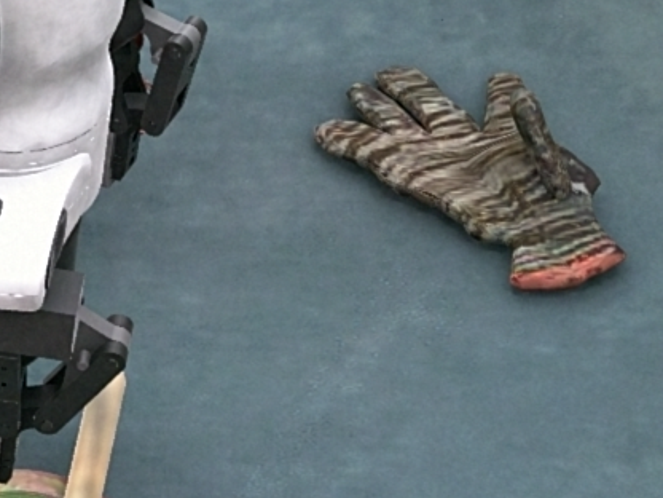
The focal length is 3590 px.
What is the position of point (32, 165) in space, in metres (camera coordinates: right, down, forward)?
(-0.116, -0.032, 1.390)

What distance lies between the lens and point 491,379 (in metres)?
1.789

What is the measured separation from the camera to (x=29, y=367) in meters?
1.749

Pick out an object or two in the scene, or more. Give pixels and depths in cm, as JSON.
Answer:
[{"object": "knit glove", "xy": [537, 182], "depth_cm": 187.7}]

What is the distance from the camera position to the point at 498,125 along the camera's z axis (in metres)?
1.925

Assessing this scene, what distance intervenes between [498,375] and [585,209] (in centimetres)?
12.6

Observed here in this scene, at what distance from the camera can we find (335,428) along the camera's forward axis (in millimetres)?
1746

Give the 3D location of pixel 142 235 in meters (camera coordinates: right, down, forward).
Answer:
(-0.097, -0.007, 1.836)

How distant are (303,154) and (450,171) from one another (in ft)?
0.262

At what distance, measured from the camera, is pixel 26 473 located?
64.29 inches

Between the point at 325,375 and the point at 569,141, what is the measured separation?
247 millimetres

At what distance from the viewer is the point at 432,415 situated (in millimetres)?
1762

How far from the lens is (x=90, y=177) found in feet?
4.659

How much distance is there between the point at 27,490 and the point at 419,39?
473 mm

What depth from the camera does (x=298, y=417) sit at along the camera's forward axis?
174.8 centimetres

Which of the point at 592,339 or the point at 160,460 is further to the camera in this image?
the point at 592,339
